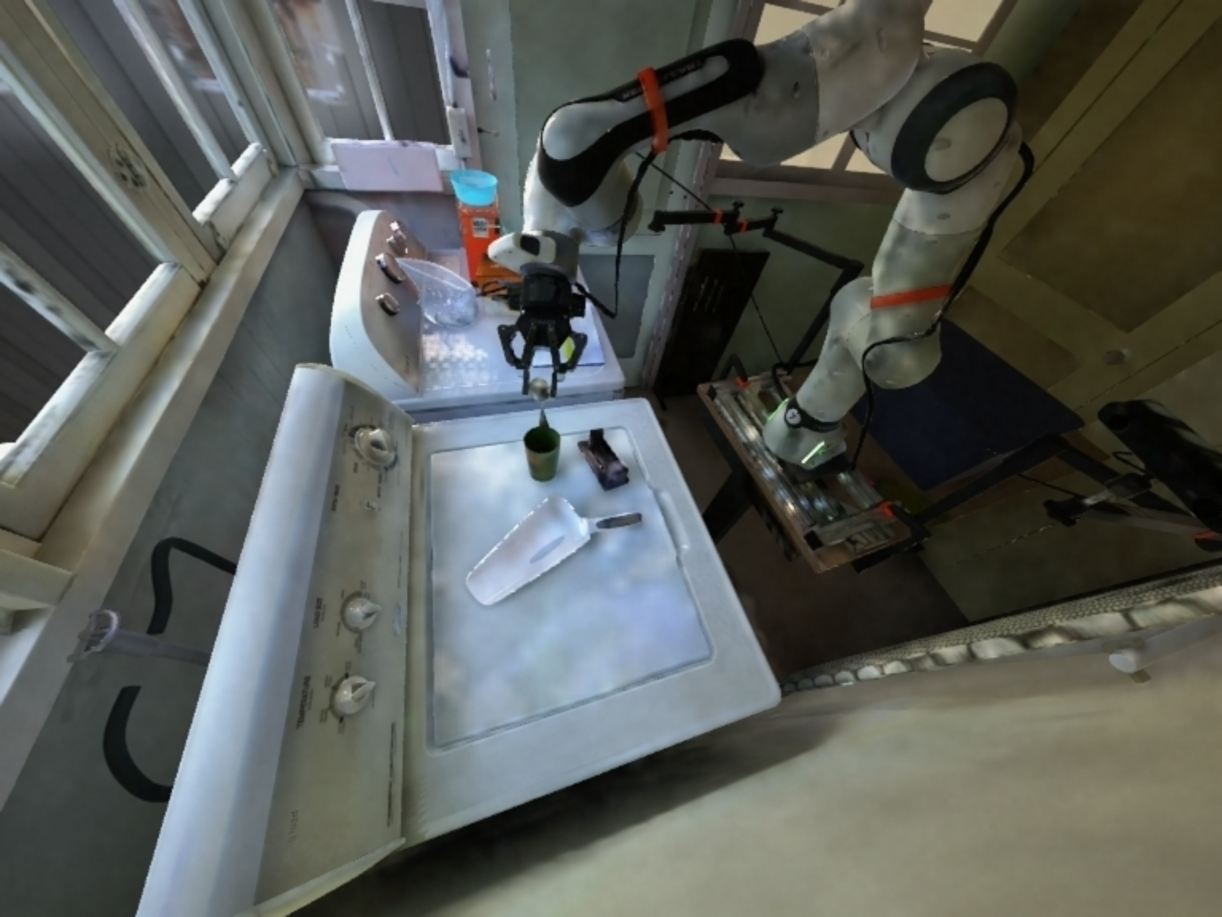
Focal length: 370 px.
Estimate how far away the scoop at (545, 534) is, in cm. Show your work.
Actual span ≈ 10.1 cm
Opposite edges: (532, 511), (560, 561)
Apparent span = √((560 − 532)² + (561 − 511)²) = 57 px
Depth = focal length × actual span / apparent span = 370 × 10.1 / 57 = 65.6 cm
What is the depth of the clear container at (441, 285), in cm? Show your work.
Actual span ≈ 13.3 cm
Opposite edges: (418, 299), (461, 277)
Apparent span = √((461 − 418)² + (299 − 277)²) = 48 px
Depth = focal length × actual span / apparent span = 370 × 13.3 / 48 = 102.5 cm
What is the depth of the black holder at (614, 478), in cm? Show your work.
Actual span ≈ 12.8 cm
Opposite edges: (590, 434), (620, 486)
Apparent span = √((620 − 590)² + (486 − 434)²) = 60 px
Depth = focal length × actual span / apparent span = 370 × 12.8 / 60 = 78.9 cm
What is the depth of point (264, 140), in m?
1.024
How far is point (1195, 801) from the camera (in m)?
0.215
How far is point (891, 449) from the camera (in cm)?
103.3
